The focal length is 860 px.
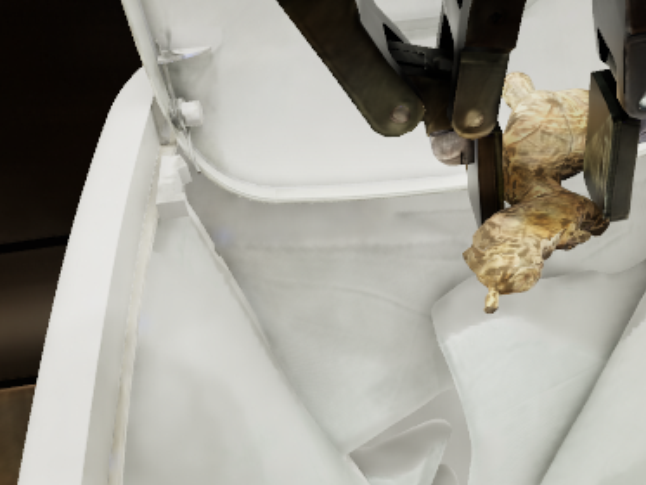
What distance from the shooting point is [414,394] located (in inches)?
20.81

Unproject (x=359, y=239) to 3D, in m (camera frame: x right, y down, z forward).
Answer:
(0.020, -0.001, 0.469)

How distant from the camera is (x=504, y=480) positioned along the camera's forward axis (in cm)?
52.3

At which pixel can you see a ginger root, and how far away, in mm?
(534, 181), 243 mm

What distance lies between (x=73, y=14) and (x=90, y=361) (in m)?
0.276

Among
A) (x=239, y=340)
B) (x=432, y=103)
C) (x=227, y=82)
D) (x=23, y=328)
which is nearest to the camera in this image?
(x=432, y=103)

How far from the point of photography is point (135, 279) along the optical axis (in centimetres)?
33.7

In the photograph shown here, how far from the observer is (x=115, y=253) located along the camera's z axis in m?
0.320

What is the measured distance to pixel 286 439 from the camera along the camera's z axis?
1.497ft

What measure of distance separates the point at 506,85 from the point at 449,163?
0.203 ft

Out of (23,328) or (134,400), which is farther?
(23,328)

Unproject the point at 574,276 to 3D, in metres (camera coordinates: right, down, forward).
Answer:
(0.149, 0.020, 0.499)

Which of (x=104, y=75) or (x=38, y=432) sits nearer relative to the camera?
(x=38, y=432)

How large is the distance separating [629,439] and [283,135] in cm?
25.0

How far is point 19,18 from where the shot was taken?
49.4 centimetres

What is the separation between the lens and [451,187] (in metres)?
0.404

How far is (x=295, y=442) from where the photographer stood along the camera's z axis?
47.0 centimetres

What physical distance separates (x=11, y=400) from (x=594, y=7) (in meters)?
0.658
